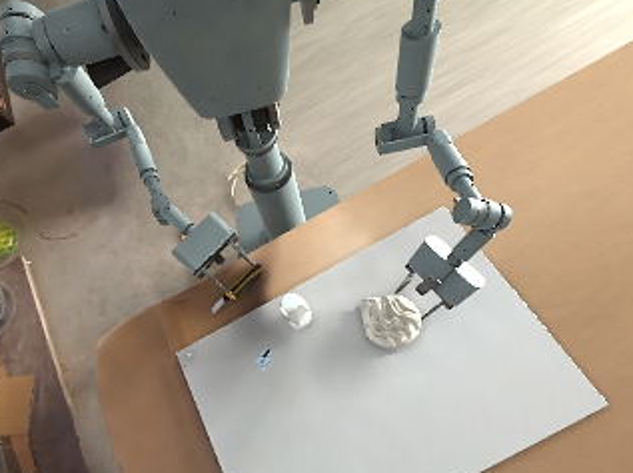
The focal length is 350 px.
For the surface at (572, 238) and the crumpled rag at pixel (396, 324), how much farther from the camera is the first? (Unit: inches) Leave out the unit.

5.8

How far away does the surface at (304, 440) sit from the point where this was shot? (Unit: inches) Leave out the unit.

33.0

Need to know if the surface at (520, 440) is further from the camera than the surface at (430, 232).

no

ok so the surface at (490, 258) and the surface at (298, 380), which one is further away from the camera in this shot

surface at (490, 258)

